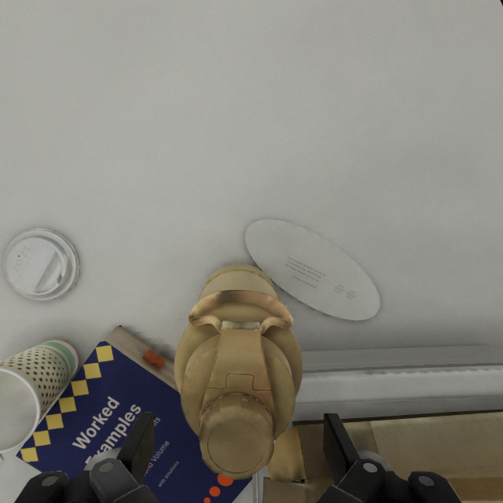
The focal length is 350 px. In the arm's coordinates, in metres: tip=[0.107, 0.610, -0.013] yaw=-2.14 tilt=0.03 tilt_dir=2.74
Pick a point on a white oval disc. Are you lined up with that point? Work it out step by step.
White oval disc: pixel (306, 272)
Going straight down, the gripper lands at: (238, 412)
Offset right in the image: about 0.084 m
Offset up in the image: about 0.038 m
Image right, in the arm's axes = (cos(yaw), sin(yaw)) = (cos(-2.14), sin(-2.14)) = (-0.539, -0.842)
Image up, in the arm's axes = (-sin(yaw), cos(yaw)) = (0.842, -0.539)
Move = offset right * image right + offset up * image up = 0.084 * (-0.539, -0.842) + 0.038 * (0.842, -0.539) = (-0.013, -0.091) m
Target = tip + move = (0.107, 0.610) + (-0.013, -0.091) = (0.094, 0.519) m
Length of the move = sqrt((-0.013)^2 + (-0.091)^2) = 0.092 m
Lined up (within 0.02 m)? 0.092 >= 0.02, so no
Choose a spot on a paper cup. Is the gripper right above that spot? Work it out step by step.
Paper cup: pixel (37, 375)
Going straight down, the gripper lands at: (238, 412)
Offset right in the image: about -0.201 m
Offset up in the image: about -0.051 m (measured in the arm's xy plane; from this camera angle, the point appears above the landing spot)
Image right, in the arm's axes = (cos(yaw), sin(yaw)) = (cos(-2.14), sin(-2.14)) = (-0.539, -0.842)
Image up, in the arm's axes = (-sin(yaw), cos(yaw)) = (0.842, -0.539)
Move = offset right * image right + offset up * image up = -0.201 * (-0.539, -0.842) + (-0.051) * (0.842, -0.539) = (0.065, 0.197) m
Target = tip + move = (0.107, 0.610) + (0.065, 0.197) = (0.172, 0.807) m
Length of the move = sqrt(0.065^2 + 0.197^2) = 0.207 m
Lined up (within 0.02 m)? 0.207 >= 0.02, so no
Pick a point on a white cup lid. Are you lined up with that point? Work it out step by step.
White cup lid: pixel (42, 251)
Going straight down, the gripper lands at: (238, 412)
Offset right in the image: about -0.231 m
Offset up in the image: about 0.065 m
Image right, in the arm's axes = (cos(yaw), sin(yaw)) = (cos(-2.14), sin(-2.14)) = (-0.539, -0.842)
Image up, in the arm's axes = (-sin(yaw), cos(yaw)) = (0.842, -0.539)
Move = offset right * image right + offset up * image up = -0.231 * (-0.539, -0.842) + 0.065 * (0.842, -0.539) = (0.179, 0.159) m
Target = tip + move = (0.107, 0.610) + (0.179, 0.159) = (0.286, 0.769) m
Length of the move = sqrt(0.179^2 + 0.159^2) = 0.239 m
Lined up (within 0.02 m)? 0.239 >= 0.02, so no
